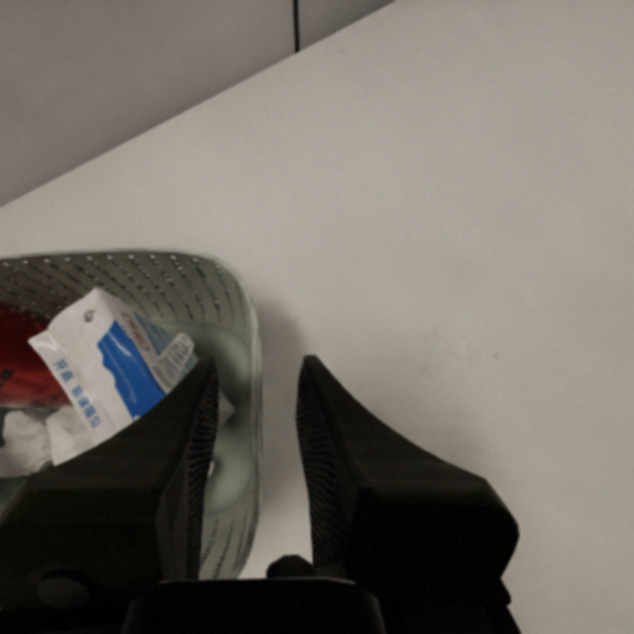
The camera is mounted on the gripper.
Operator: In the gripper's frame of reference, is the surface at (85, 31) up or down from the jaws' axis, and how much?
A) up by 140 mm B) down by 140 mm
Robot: A
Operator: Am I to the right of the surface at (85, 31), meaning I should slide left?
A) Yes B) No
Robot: A
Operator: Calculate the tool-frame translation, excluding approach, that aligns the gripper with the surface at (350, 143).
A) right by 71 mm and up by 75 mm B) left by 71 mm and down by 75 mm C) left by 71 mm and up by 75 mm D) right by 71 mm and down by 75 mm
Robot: A
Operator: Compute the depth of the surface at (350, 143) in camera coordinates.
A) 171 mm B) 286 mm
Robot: B
